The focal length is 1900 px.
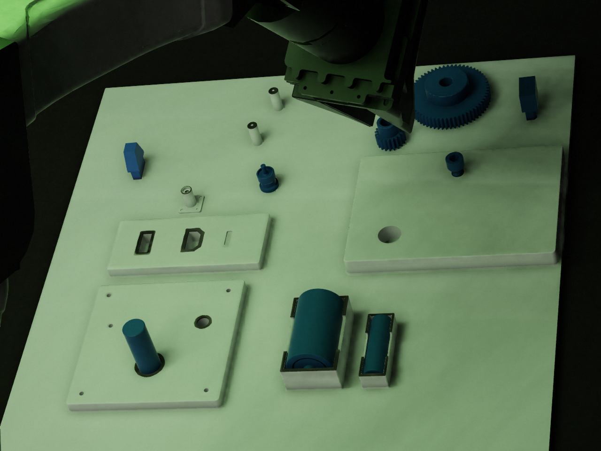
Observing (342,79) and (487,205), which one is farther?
(487,205)

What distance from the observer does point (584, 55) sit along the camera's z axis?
1462mm

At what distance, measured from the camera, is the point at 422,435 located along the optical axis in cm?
123.3

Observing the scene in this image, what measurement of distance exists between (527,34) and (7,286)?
0.639 metres

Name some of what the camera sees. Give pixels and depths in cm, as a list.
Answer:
- small blue bolt [456,168]: 136.4 cm
- small blue block [134,157]: 145.2 cm
- large blue gear [454,91]: 142.5 cm
- small blue peg [270,185]: 142.0 cm
- blue short cylinder [134,341]: 128.7 cm

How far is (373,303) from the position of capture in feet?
4.340

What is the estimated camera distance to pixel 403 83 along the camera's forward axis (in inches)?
48.63

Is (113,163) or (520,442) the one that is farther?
(113,163)

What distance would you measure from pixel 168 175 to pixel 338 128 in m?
0.136

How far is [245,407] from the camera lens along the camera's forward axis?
4.209 feet

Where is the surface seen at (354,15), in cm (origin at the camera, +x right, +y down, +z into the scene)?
(3.4, -13.1, 118.4)

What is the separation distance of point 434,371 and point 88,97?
0.442 m

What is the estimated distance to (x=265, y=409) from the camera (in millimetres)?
1277

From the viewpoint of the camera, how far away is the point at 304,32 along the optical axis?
1.161 meters

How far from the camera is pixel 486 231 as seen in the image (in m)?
1.327

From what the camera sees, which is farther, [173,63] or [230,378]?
[173,63]

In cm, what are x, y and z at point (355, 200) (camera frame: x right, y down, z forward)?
(4.0, -1.8, 137.8)

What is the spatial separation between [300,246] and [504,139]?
17.3cm
